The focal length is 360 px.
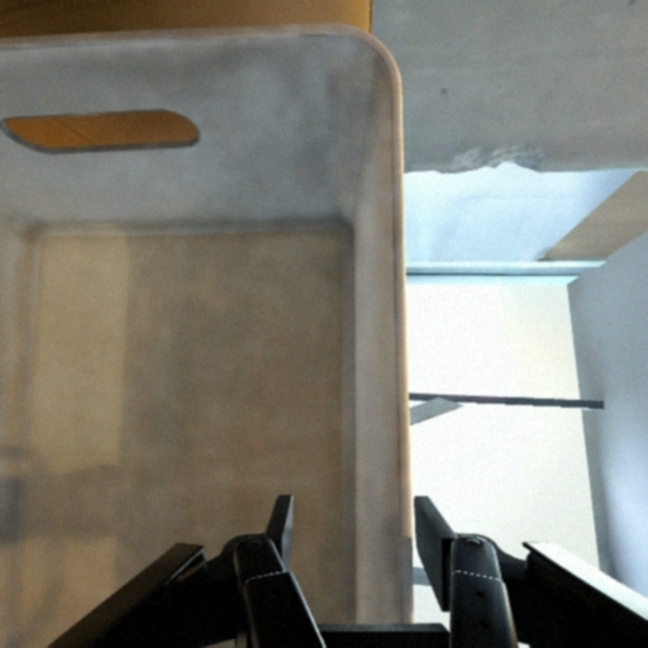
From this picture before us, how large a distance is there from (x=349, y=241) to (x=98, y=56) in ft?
0.591

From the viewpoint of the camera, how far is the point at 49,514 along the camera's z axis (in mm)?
280

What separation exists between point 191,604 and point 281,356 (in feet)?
0.632

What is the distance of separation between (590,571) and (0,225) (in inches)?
15.13

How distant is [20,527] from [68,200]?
0.825 ft

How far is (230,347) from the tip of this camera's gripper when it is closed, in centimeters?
16.9

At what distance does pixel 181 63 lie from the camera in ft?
0.480

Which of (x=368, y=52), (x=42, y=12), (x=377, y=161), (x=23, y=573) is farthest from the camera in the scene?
(x=23, y=573)

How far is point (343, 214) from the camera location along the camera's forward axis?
0.273 metres

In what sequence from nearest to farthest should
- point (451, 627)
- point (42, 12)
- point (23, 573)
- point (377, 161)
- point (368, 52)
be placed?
point (451, 627), point (368, 52), point (377, 161), point (42, 12), point (23, 573)

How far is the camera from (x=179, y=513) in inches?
10.84

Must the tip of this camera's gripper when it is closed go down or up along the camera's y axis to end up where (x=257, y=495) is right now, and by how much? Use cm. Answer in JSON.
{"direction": "down", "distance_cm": 4.8}

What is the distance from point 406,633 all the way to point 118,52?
208 mm

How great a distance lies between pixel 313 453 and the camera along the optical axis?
0.892ft

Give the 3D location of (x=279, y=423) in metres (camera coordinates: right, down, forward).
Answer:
(-0.034, 0.076, 0.276)

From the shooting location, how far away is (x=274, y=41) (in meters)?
0.136

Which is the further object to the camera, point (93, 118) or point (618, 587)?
point (93, 118)

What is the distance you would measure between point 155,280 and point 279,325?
4.25 inches

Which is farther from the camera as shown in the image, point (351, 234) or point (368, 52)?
point (351, 234)

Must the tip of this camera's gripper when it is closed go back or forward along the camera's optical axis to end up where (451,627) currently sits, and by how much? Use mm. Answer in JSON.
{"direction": "back", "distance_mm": 82}

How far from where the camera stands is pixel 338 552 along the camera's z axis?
26.4 cm

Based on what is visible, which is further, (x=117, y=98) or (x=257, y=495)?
(x=257, y=495)

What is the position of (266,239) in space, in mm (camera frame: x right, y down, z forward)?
(-46, -67, 287)

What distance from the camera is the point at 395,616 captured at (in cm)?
12.2

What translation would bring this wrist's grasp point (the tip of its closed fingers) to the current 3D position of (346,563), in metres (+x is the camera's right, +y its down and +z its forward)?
(0.004, 0.092, 0.110)

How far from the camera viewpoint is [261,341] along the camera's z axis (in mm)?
282

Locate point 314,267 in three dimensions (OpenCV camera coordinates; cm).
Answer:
(-0.7, -4.4, 28.3)
